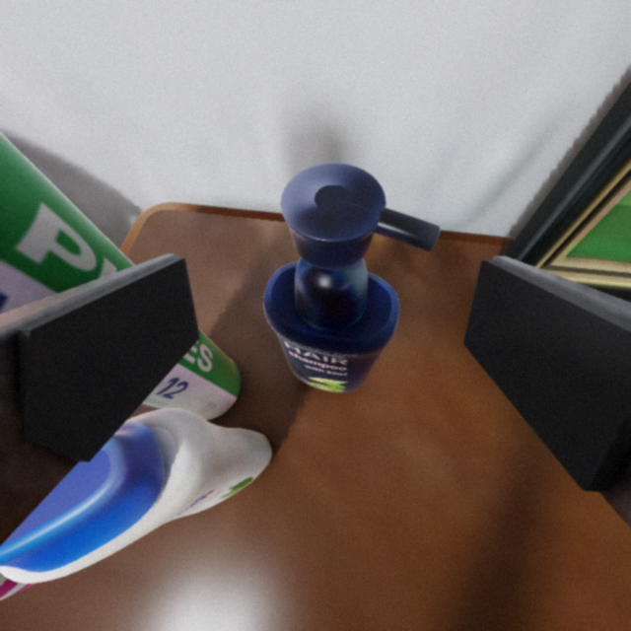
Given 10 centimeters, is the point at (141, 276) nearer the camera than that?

yes

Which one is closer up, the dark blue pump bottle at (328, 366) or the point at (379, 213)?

point at (379, 213)

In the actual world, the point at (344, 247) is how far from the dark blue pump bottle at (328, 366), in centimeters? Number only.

12

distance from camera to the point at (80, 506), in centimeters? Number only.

9

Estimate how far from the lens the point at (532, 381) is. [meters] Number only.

0.06

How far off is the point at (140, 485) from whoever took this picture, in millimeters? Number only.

104

